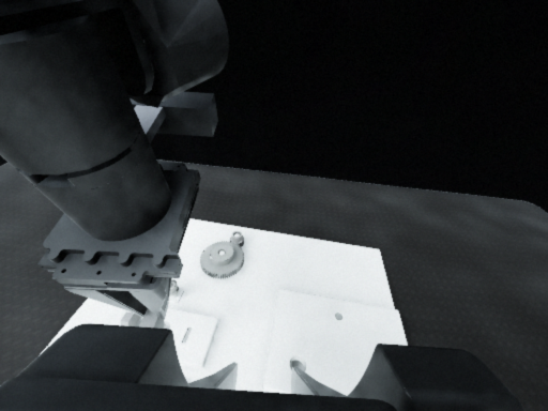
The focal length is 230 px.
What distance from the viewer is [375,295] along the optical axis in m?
0.317

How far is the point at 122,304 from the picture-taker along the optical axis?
0.567 feet

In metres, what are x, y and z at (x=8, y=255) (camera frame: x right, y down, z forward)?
(-0.383, 0.072, 0.336)

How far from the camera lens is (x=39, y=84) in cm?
7.5

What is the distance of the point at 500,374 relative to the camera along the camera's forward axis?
0.258 meters

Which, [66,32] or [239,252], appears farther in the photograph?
[239,252]

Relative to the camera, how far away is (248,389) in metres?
0.229

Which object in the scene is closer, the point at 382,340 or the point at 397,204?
the point at 382,340

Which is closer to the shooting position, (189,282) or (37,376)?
(37,376)

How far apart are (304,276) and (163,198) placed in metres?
0.241

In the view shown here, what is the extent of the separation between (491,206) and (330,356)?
1.721ft

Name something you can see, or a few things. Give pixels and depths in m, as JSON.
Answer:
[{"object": "large gray gear", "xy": [226, 261], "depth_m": 0.323}]

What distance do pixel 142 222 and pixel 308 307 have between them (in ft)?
0.720

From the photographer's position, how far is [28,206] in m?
0.418

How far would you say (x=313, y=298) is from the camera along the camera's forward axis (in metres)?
0.294

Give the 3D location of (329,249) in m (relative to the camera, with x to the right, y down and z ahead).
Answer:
(0.089, 0.072, 0.376)

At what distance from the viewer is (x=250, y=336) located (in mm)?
266

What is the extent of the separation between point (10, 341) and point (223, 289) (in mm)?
228
